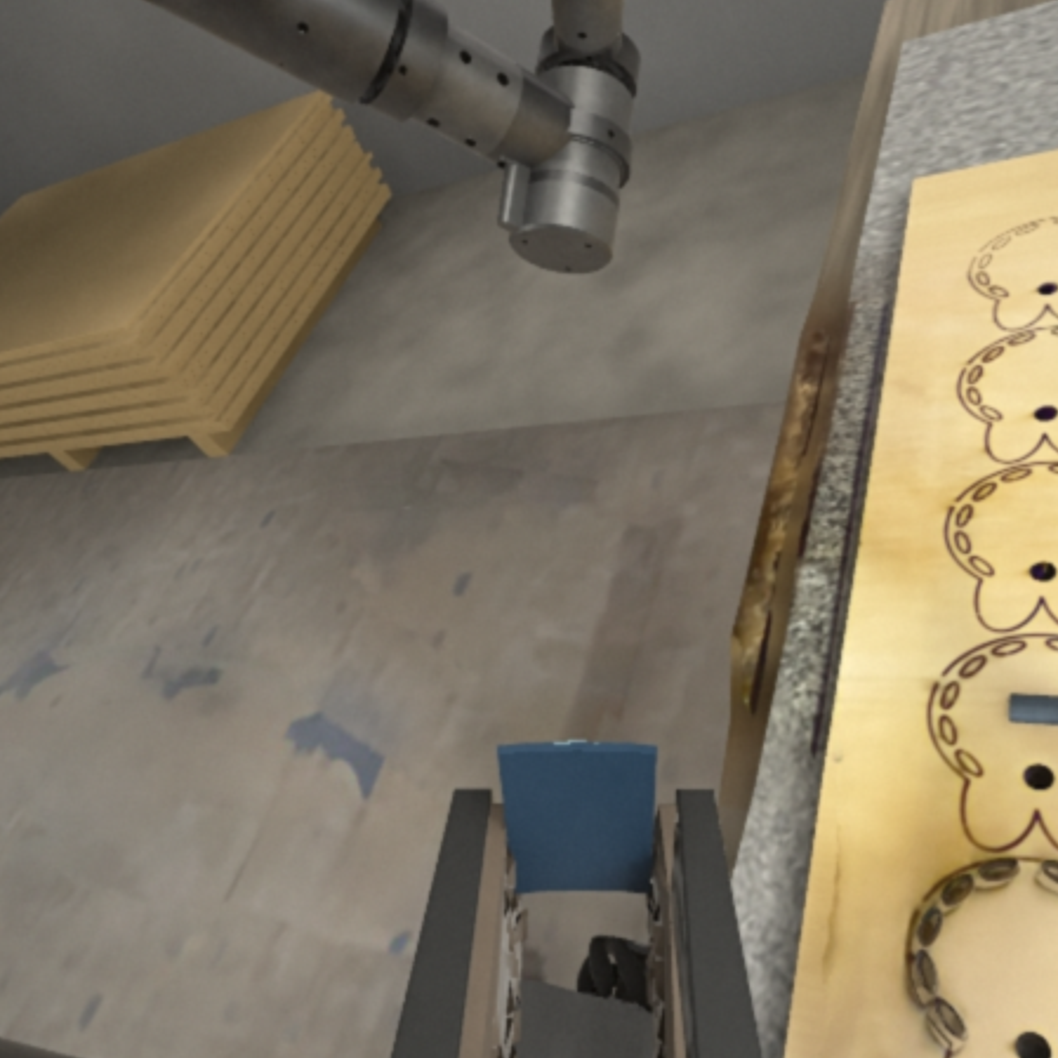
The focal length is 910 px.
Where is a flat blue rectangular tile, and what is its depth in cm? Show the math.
Position in the image: (585, 804)
Edge pixels: (504, 818), (655, 818)
Size in the image = 655 − 504 = 151 px
True size ≈ 1.6 cm
Depth = focal length × true size ÷ size in the image = 910 × 1.6 ÷ 151 = 9.6 cm
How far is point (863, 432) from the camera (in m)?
0.514
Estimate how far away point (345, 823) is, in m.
1.778
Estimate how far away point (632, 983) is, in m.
1.173
